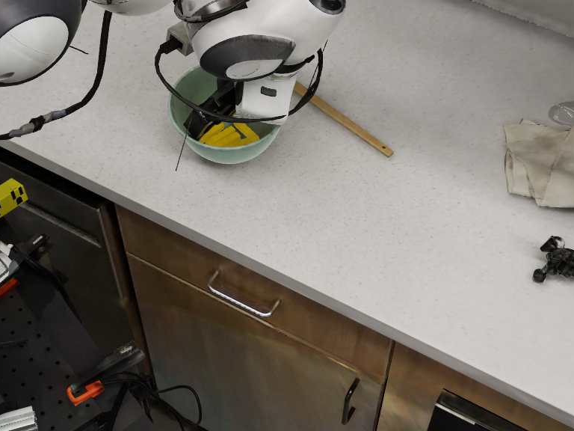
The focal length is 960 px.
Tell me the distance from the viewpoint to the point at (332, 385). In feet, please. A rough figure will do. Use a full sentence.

The depth of the point at (332, 385) is 5 feet.

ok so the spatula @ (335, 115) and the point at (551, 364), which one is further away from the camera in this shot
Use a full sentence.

Of the spatula @ (335, 115) and the point at (551, 364), the one farther from the camera is the spatula @ (335, 115).

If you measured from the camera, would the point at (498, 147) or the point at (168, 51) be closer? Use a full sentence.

Of the point at (498, 147) and the point at (168, 51), the lower depth value goes to the point at (168, 51).

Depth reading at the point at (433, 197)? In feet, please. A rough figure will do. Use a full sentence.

The camera is separated from the point at (433, 197) by 4 feet.

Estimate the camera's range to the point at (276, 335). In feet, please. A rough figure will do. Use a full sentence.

The estimated depth of the point at (276, 335) from the camera is 5 feet.

